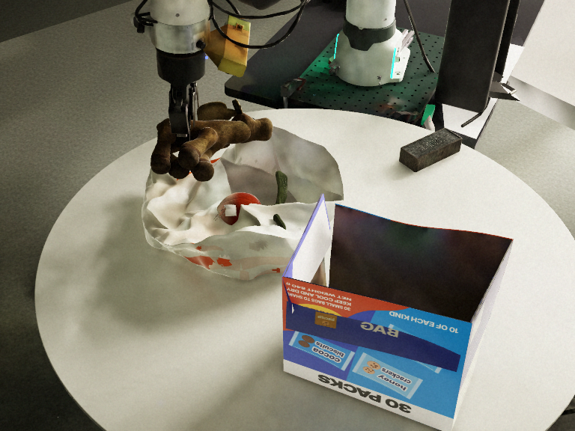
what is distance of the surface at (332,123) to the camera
About 1.62 m.
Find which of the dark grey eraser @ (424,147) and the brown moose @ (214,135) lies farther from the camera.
The dark grey eraser.
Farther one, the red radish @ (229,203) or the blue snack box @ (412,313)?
The red radish.
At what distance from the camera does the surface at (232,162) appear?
About 1.41 m.
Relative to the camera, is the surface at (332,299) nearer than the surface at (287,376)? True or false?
True.
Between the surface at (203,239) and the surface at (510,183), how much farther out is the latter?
About 0.25 m.
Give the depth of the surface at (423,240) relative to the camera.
About 1.06 m.
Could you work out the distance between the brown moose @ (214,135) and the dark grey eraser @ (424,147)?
About 0.46 m.
